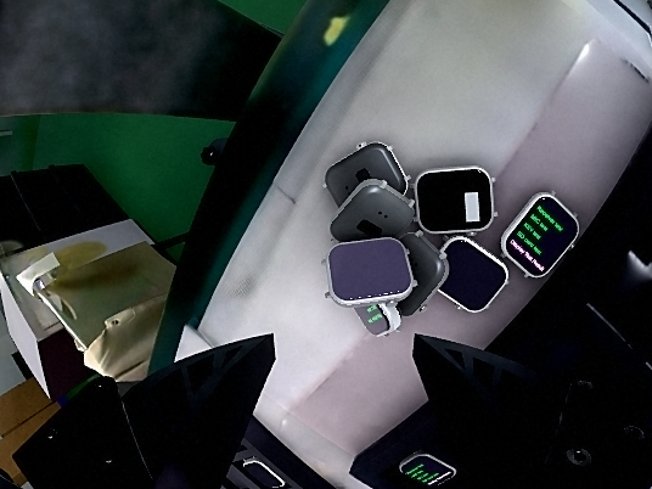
The dark-screened watch at pixel (x=464, y=279) and point (x=498, y=63) are 128 mm apart.
From the lens, the dark-screened watch at pixel (x=464, y=279) is about 175 mm away.
Measured in 3D, the distance from point (x=51, y=67) to point (x=257, y=226) is 177 mm.
Point (x=51, y=67) appears at a camera distance of 108 mm.
